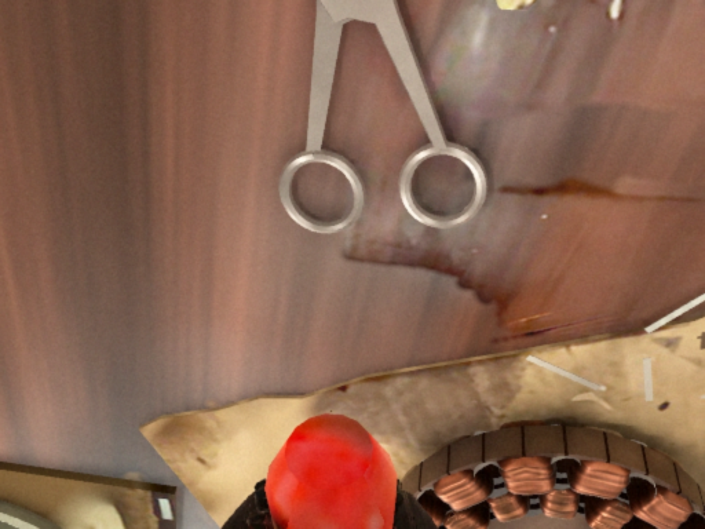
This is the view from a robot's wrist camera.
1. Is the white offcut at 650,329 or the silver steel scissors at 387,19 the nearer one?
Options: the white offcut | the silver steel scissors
the silver steel scissors
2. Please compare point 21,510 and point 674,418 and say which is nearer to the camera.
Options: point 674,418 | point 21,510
point 674,418
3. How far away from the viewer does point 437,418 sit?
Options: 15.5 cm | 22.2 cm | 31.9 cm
31.9 cm
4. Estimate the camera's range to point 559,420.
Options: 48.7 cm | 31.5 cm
31.5 cm
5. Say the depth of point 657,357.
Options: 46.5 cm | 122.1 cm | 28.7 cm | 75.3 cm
28.7 cm
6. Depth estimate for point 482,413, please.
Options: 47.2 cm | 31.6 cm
31.6 cm
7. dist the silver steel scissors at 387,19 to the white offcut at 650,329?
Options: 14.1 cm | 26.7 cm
14.1 cm
